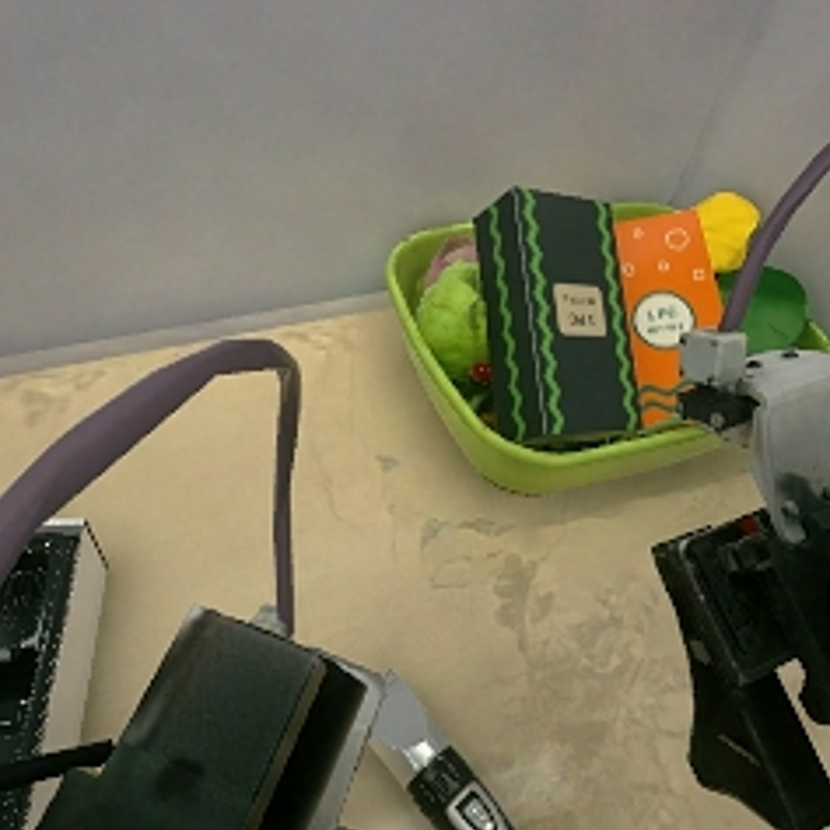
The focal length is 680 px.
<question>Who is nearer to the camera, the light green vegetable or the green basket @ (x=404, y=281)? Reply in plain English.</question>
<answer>Of the light green vegetable and the green basket @ (x=404, y=281), the lower depth value goes to the light green vegetable.</answer>
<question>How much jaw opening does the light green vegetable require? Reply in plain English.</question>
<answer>Side to side, the width of the light green vegetable is about 5.3cm.</answer>
